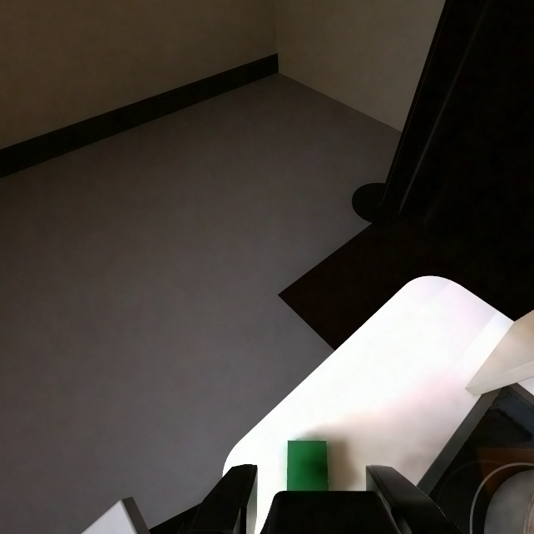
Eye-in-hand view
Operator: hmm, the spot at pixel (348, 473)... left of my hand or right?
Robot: Right.
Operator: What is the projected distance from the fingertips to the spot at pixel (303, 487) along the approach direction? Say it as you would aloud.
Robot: Four centimetres.
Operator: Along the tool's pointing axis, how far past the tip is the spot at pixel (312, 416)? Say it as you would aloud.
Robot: Nine centimetres.
